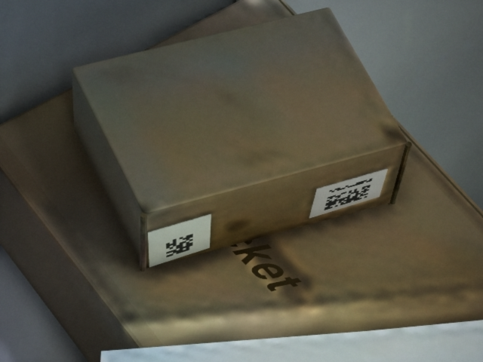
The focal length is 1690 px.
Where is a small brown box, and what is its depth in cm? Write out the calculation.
Location: (198, 169)
Endpoints: (95, 173), (380, 96)
Span in the image = √((380 - 95)² + (173 - 96)²) = 295 px
Actual span ≈ 13.8 cm
Distance = focal length × actual span / span in the image = 1690 × 13.8 / 295 = 79.1 cm
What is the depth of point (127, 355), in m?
0.741
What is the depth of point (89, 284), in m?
0.778
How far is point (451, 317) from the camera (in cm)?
77.9
